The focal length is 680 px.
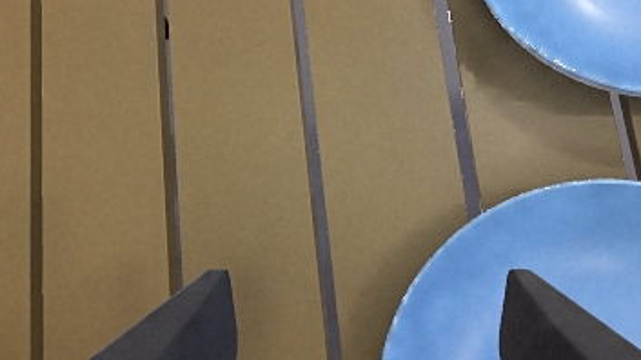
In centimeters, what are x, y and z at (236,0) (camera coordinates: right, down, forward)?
(-3.3, -7.1, 27.2)

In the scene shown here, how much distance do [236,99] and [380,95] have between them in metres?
0.055

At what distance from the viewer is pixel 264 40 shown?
0.871ft

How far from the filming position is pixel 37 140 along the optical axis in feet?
0.924

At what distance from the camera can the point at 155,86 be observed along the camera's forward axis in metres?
0.271

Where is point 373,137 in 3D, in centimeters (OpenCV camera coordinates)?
(1.9, -1.6, 24.7)

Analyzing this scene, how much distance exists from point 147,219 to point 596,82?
6.49 inches

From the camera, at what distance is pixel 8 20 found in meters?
0.293

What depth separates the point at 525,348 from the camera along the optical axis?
8.0 cm

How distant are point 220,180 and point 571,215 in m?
0.126

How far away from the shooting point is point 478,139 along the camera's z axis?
0.238 m

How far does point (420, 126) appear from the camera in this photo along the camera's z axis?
0.244m

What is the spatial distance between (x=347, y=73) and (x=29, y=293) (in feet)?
0.477

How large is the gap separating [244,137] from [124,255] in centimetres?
6.3

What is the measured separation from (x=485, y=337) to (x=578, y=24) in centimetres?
11.5

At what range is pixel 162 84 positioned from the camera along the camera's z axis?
274mm

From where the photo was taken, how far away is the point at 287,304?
238 millimetres

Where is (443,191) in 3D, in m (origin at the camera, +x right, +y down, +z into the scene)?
(0.044, 0.004, 0.236)
